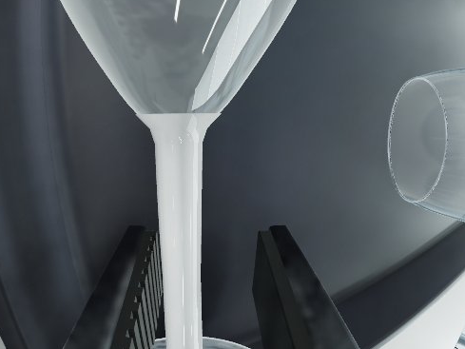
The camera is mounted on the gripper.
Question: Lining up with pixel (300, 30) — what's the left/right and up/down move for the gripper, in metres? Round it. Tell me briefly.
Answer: It needs 0.04 meters right and 0.06 meters up.

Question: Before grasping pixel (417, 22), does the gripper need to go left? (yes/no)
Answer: no

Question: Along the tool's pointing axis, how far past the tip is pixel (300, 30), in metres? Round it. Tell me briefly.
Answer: Estimated 0.06 meters.

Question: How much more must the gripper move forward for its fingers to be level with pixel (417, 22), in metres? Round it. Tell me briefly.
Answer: Roughly 0.09 meters ahead of the tips.

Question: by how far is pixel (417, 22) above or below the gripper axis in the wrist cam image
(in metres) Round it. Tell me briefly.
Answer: Around 0.08 meters up, I think.

